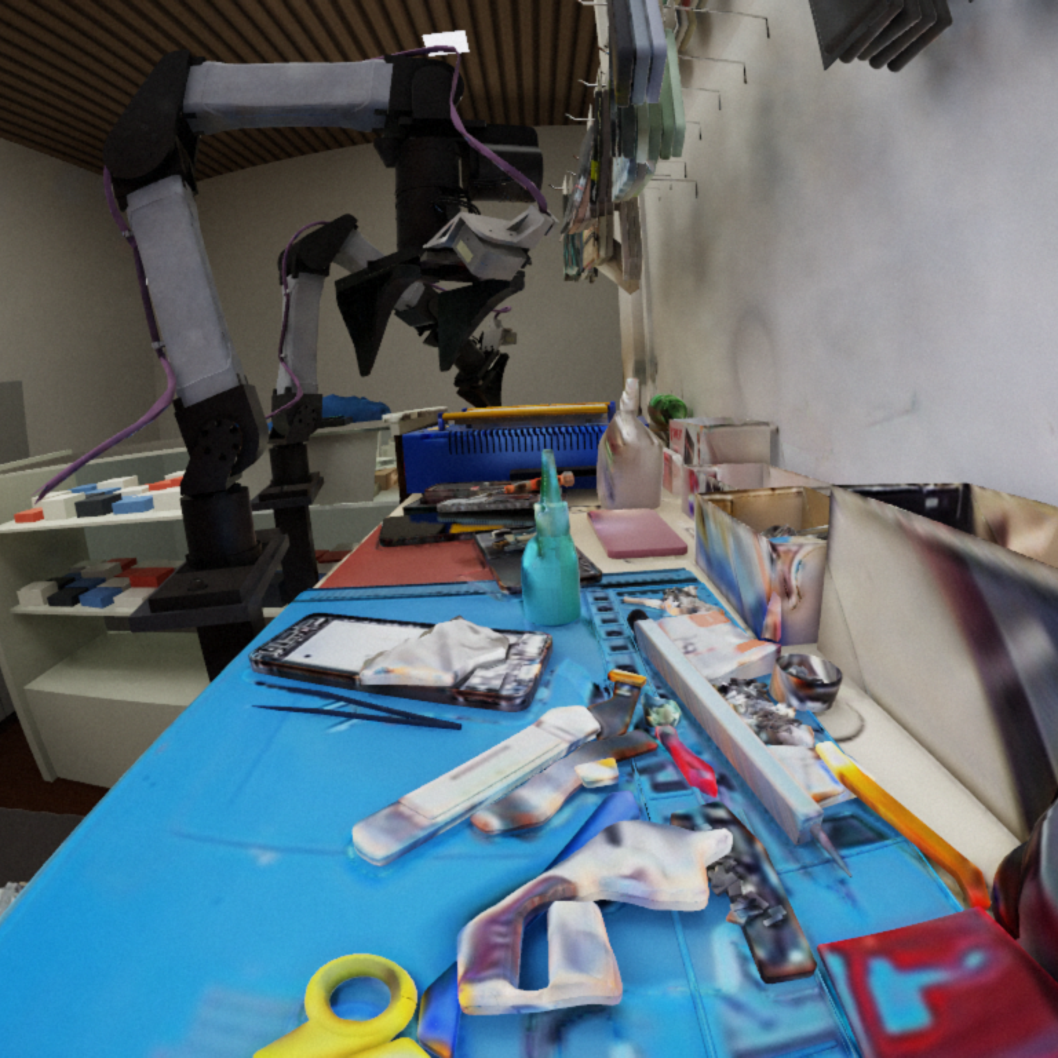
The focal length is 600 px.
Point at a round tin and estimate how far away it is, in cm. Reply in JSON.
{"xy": [810, 685], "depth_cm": 23.9}
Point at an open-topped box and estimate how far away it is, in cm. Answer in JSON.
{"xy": [1007, 703], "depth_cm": 15.7}
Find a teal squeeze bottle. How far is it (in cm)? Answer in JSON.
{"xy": [553, 548], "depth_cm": 35.1}
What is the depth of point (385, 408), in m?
1.20
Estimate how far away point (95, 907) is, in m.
0.13
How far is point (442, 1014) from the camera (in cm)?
11.1
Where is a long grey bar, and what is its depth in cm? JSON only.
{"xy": [699, 695], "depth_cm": 24.1}
